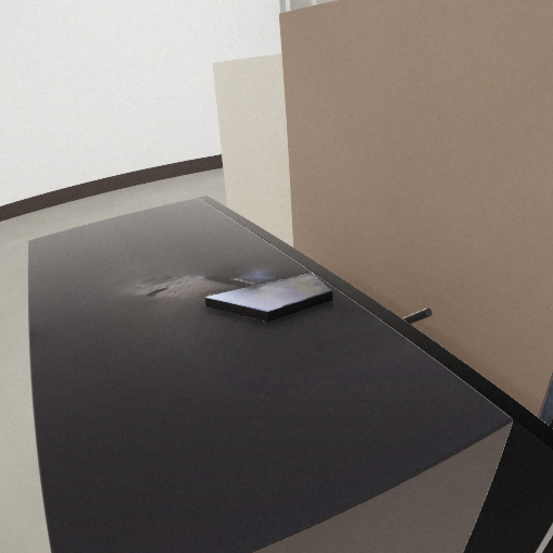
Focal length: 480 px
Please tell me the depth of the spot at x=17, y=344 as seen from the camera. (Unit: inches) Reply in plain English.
Looks like 52.2 inches.
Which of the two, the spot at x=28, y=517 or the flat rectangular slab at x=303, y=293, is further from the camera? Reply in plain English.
The spot at x=28, y=517, I'd say.
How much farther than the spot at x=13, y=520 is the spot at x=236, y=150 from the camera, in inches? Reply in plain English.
I'd say 19.1 inches.
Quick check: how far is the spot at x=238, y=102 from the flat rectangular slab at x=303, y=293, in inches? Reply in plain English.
That's roughly 37.2 inches.
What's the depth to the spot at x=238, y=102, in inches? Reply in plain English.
44.4 inches from the camera.
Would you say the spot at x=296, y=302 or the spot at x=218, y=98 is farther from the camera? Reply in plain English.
The more distant is the spot at x=218, y=98.
